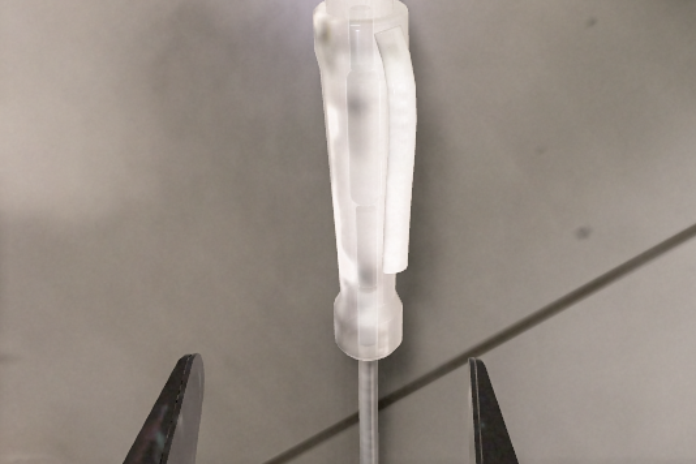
I need to move sideways to line up with the clear tester screwdriver at <372, 322>, and the move is 0.003 m right.
Projected onto the approach axis, the distance from the fingertips to the clear tester screwdriver at <372, 322> comes to 0.030 m.
To be level with the spot at pixel <374, 369>, the gripper must still advance 0.031 m.
The camera is separated from the spot at pixel <372, 442> by 0.193 m.
For the fingertips to be even with the spot at pixel <360, 439>, the arm must advance 0.027 m.
The lateral shift required before the jaws line up with the spot at pixel <374, 369> is 0.003 m right.
